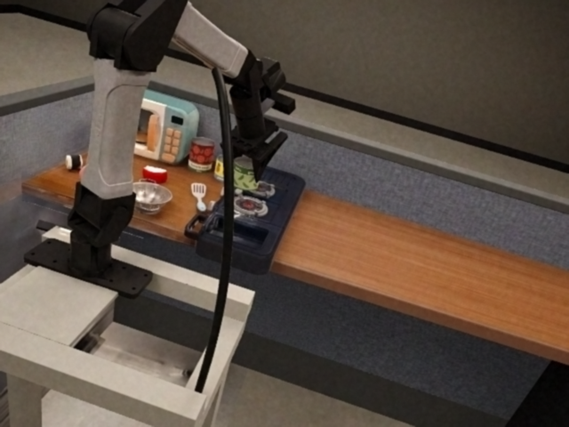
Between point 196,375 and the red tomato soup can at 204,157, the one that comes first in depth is point 196,375.
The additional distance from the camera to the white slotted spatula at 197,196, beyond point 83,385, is 494 millimeters.
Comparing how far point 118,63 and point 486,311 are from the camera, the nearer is point 118,63.
